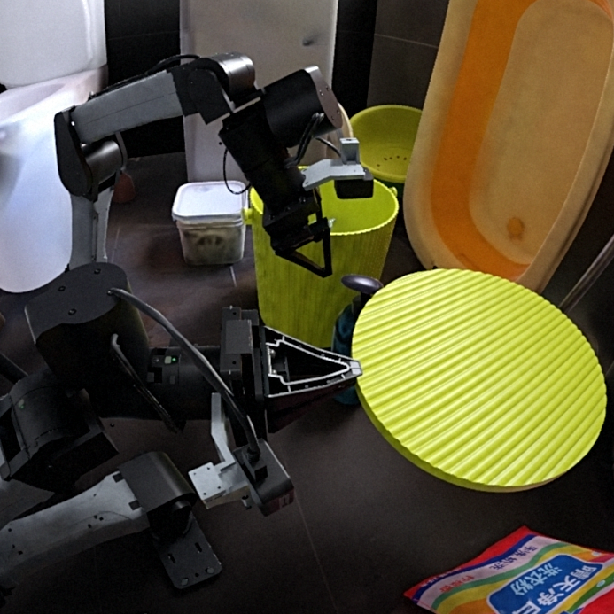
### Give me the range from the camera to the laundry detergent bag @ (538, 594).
27.6 centimeters

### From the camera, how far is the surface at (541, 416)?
25.5 centimeters

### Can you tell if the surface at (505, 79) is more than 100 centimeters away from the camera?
no

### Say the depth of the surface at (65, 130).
38.4 centimeters

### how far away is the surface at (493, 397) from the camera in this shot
27.3 centimeters

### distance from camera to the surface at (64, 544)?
28.4 centimeters

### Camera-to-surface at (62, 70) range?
86.9 centimeters

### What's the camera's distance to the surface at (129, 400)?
24.8 centimeters

